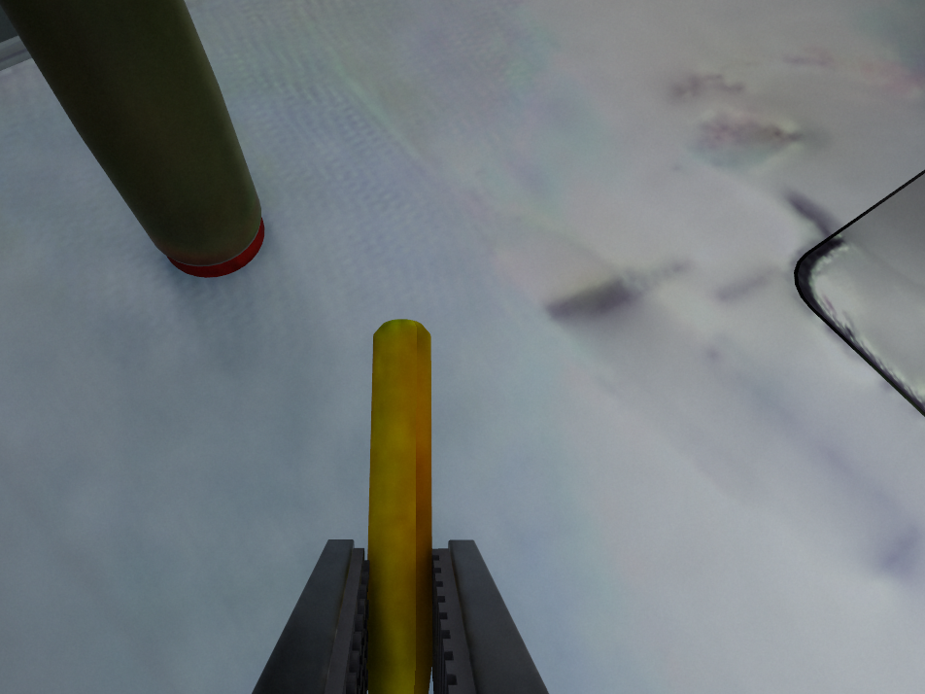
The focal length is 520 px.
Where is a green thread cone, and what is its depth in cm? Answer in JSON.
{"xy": [87, 45], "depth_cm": 10.7}
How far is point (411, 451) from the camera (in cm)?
9.3
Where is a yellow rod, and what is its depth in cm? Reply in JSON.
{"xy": [395, 659], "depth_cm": 8.4}
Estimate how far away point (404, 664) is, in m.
0.084
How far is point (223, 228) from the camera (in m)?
0.166
